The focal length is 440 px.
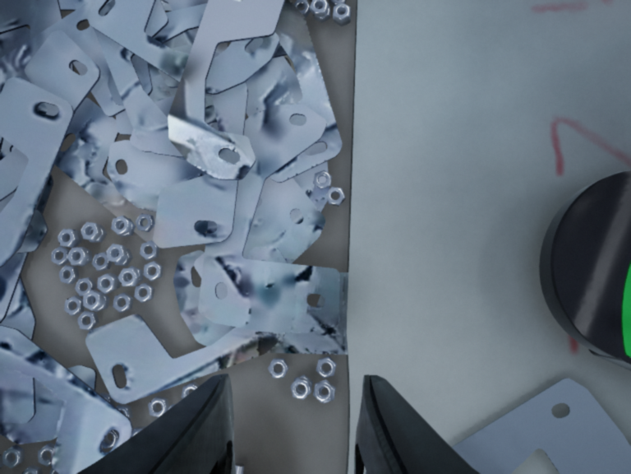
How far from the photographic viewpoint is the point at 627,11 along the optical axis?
0.586ft

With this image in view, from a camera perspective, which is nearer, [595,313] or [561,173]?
[595,313]

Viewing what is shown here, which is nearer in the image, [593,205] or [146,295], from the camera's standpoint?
[593,205]

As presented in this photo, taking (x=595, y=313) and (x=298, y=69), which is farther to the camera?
(x=298, y=69)

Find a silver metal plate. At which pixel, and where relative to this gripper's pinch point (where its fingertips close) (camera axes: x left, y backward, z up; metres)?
(108, 340), offset (0.077, -0.086, -0.008)

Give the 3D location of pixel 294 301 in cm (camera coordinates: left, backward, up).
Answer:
(0.8, -16.3, -2.4)

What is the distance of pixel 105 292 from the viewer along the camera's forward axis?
0.173 m

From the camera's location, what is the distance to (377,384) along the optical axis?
7.9cm

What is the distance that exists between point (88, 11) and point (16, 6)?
37mm

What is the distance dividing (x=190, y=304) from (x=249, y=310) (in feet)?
0.086

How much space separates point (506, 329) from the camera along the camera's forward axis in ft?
0.540

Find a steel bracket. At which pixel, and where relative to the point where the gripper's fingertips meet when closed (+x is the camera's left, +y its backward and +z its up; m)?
[123,19], offset (0.077, -0.101, 0.125)

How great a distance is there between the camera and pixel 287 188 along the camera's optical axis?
17.6 cm

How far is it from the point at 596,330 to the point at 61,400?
0.647 ft

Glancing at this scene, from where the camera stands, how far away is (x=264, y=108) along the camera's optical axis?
0.182 m

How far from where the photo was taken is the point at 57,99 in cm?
18.1

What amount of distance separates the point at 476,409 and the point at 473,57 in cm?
13.9

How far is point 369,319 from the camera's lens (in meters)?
0.167

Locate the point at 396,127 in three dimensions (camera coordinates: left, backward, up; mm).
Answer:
(-33, -178, 44)
